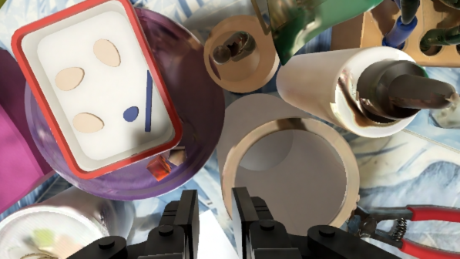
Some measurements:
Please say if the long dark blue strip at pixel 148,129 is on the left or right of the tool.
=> Left.
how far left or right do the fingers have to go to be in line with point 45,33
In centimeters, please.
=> 13.3 centimeters left to line up with point 45,33.
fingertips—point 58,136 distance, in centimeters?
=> 17.4 centimeters.
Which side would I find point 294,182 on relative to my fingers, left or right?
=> Right!
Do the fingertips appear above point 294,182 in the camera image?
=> No.
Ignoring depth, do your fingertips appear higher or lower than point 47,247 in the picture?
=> The fingertips are higher in the picture.
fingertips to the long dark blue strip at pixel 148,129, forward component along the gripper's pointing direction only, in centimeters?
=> Estimated 13.4 centimeters.
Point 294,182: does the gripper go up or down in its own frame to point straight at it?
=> It's down in the gripper's frame.
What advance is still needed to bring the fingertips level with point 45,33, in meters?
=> Close to 0.133 meters.
